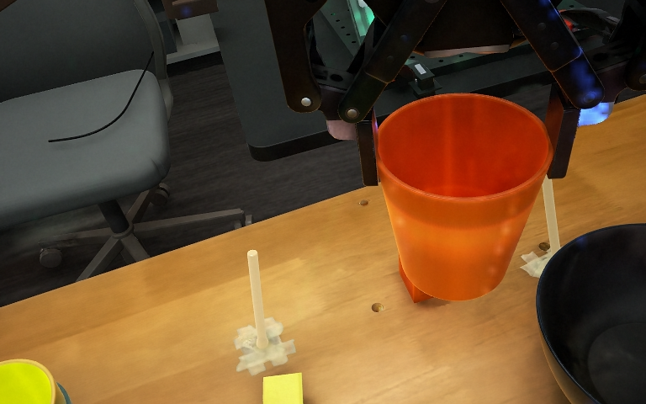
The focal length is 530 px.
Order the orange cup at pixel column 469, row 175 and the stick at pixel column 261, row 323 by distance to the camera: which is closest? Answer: The orange cup
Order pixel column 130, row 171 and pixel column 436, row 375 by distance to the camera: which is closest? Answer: Pixel column 436, row 375
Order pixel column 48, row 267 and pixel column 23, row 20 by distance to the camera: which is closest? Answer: Pixel column 23, row 20
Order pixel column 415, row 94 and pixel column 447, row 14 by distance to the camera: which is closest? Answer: Pixel column 447, row 14
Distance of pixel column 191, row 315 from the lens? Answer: 46.3 cm
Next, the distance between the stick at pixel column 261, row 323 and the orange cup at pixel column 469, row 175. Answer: 20.8 cm
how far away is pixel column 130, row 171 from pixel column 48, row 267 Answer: 78.2 cm
